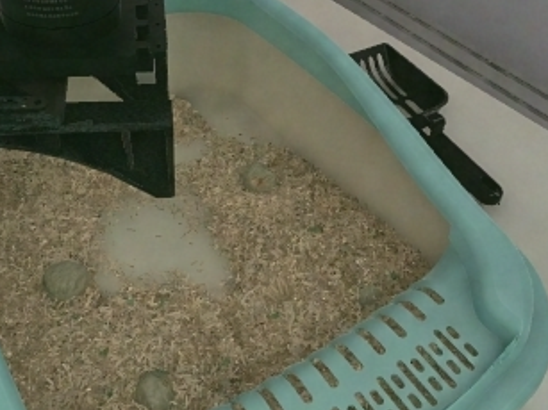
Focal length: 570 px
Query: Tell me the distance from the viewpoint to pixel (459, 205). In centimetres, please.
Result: around 34.5 cm
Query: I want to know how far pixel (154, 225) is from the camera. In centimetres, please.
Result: around 49.3 cm
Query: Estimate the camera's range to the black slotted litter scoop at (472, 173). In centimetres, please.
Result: around 50.1 cm
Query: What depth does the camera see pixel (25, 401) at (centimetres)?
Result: around 36.6 cm
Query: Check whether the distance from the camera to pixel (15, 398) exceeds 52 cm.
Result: nope
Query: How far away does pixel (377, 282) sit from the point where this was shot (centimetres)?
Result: around 41.3 cm
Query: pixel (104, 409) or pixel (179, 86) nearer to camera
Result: pixel (104, 409)
